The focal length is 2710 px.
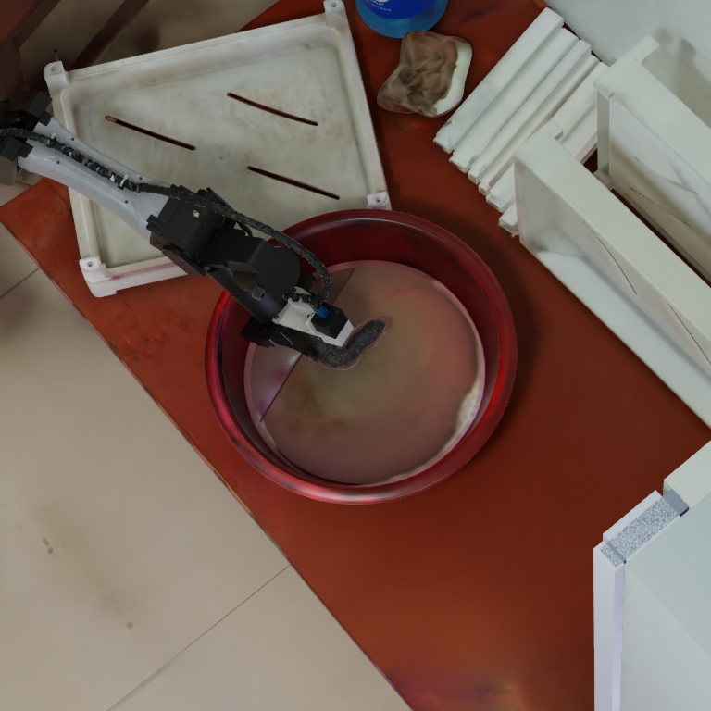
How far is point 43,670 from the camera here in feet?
12.371

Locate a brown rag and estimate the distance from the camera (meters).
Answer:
[428,93], 3.437 meters

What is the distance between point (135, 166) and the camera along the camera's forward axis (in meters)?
3.457

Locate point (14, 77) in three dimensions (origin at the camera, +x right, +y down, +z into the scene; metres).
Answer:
(-0.477, -0.389, 3.779)

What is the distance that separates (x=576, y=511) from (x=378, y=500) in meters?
0.258

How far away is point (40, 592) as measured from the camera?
380.8cm

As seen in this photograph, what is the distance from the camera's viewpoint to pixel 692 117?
10.204 ft

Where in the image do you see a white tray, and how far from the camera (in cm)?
(629, 288), 330.7 cm

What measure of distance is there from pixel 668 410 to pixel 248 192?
601 millimetres

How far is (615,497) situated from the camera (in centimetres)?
327.1

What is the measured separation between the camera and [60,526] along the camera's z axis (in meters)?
3.839

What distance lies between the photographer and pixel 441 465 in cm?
318.2

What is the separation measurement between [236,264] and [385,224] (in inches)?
9.62

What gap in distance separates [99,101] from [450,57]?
0.456 m

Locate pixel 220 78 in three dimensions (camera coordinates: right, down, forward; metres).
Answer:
(-0.174, -0.357, 3.488)

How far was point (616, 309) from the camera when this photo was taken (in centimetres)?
333.3

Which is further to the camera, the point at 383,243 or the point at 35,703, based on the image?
the point at 35,703

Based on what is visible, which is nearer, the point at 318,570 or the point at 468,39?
the point at 318,570

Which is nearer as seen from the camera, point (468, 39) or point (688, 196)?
point (688, 196)
